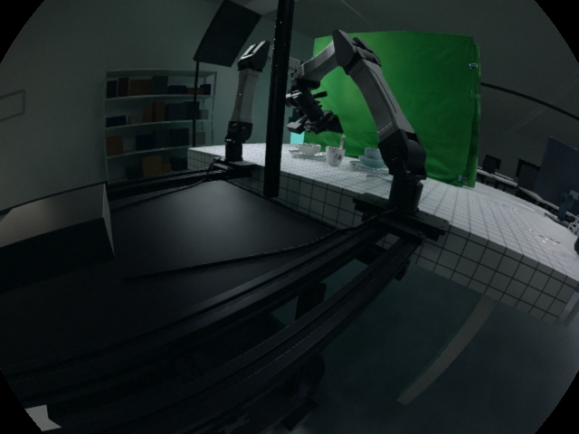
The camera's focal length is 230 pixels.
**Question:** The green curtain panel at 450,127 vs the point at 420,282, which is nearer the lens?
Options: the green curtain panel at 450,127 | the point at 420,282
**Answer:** the green curtain panel at 450,127

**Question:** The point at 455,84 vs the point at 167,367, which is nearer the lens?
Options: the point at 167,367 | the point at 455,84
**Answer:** the point at 167,367

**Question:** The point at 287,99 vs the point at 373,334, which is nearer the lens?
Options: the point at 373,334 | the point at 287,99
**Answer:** the point at 287,99

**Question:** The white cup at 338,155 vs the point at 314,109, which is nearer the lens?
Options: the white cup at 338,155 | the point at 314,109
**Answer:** the point at 314,109

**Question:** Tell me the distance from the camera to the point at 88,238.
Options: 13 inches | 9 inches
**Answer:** 9 inches

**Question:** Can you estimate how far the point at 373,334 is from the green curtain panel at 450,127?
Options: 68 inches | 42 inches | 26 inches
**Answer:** 42 inches

